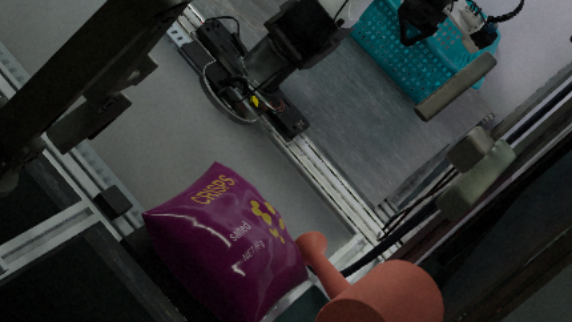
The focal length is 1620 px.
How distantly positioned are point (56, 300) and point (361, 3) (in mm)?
1058

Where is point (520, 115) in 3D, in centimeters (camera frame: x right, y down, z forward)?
(42.8, -8.3, 293.9)

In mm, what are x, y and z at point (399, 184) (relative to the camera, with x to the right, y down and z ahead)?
(168, 35, 2403)

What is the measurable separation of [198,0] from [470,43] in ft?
1.497

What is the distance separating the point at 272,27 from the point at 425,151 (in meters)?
0.458

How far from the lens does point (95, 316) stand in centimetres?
303.5

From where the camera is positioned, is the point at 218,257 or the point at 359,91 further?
the point at 359,91

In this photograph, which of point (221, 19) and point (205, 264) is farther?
point (221, 19)

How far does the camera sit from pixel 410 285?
180.9 cm

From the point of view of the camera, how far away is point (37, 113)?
146.9 centimetres

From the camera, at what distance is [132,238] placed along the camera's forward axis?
1.780 m

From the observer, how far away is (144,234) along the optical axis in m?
1.802

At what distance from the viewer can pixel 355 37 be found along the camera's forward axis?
8.654 ft

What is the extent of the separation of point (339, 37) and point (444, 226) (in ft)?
1.269

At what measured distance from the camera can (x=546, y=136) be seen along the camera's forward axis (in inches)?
74.00

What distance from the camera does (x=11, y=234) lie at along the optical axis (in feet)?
9.897

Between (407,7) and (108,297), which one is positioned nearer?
(407,7)

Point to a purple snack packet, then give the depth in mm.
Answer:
[249,273], 1768 mm
